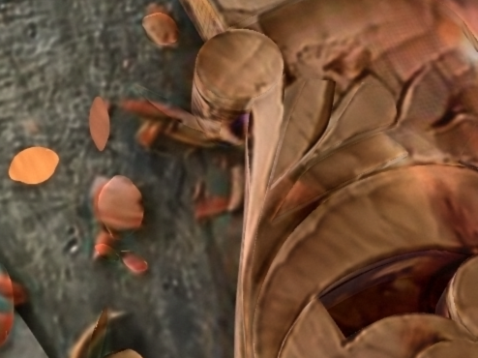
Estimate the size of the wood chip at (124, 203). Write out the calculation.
Real size ≈ 2.1 cm
Edges: (101, 219), (140, 193)
Apparent size = √((140 − 101)² + (219 − 193)²) = 47 px
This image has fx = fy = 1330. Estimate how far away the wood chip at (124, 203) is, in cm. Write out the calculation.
Depth = focal length × real size ÷ apparent size = 1330 × 2.1 ÷ 47 = 59.4 cm
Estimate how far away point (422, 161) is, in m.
0.561
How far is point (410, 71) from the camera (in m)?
0.582
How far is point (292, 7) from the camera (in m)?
0.597
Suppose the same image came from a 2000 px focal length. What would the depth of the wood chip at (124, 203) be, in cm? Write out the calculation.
Depth = focal length × real size ÷ apparent size = 2000 × 2.1 ÷ 47 = 89.4 cm
